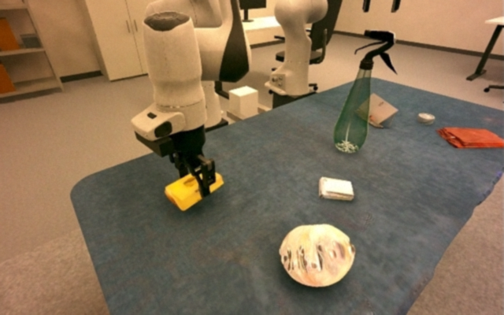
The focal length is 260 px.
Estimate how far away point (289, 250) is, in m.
0.437
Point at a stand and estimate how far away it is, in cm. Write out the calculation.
Location: (381, 110)
Endpoints: (372, 126), (385, 100)
Apparent size = √((385 − 372)² + (126 − 100)²) = 29 px
True size ≈ 10.4 cm
Distance from the camera = focal length × true size / apparent size = 260 × 10.4 / 29 = 93.2 cm
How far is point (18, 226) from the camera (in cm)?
150.6
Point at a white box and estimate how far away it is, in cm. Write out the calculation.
Location: (330, 192)
Endpoints: (319, 187), (352, 190)
Apparent size = √((352 − 319)² + (190 − 187)²) = 33 px
True size ≈ 7.8 cm
Distance from the camera = focal length × true size / apparent size = 260 × 7.8 / 33 = 61.5 cm
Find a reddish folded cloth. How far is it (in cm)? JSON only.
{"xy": [468, 139], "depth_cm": 82.5}
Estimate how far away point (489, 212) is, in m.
1.593
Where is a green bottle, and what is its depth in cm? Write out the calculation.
Location: (350, 119)
Endpoints: (347, 152), (361, 69)
Apparent size = √((361 − 347)² + (152 − 69)²) = 84 px
True size ≈ 23.4 cm
Distance from the camera = focal length × true size / apparent size = 260 × 23.4 / 84 = 72.4 cm
